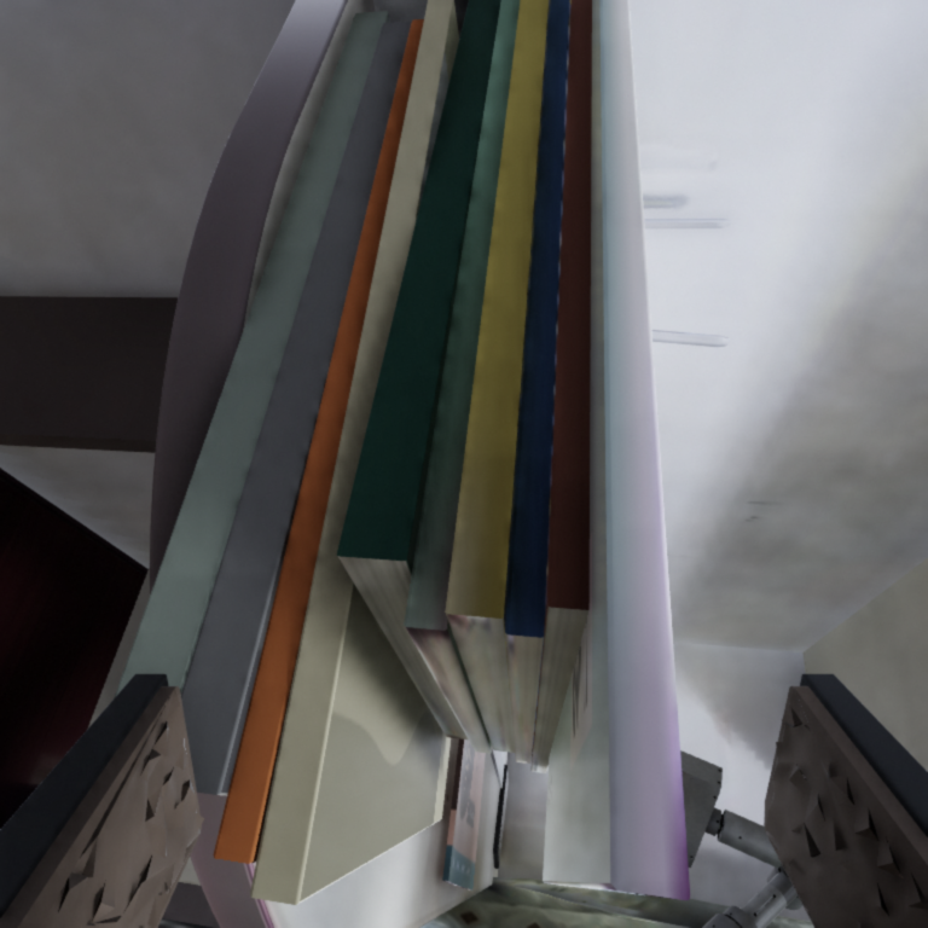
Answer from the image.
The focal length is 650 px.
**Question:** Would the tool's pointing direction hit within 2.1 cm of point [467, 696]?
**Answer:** No

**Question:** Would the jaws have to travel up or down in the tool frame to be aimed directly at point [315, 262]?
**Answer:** Up

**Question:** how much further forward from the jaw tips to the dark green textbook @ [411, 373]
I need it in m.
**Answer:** Approximately 0.074 m

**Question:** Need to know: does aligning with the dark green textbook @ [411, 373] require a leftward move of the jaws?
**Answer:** Yes

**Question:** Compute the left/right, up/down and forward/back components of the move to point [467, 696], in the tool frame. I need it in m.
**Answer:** Left: 0.002 m, down: 0.047 m, forward: 0.072 m

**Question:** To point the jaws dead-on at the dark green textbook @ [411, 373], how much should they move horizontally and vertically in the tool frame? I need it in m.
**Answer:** Left: 0.015 m, up: 0.039 m

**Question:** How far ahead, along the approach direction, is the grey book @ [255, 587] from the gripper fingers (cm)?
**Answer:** Approximately 5.2 cm

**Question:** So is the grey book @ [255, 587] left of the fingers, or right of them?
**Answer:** Left

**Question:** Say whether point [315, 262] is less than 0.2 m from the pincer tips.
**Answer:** Yes

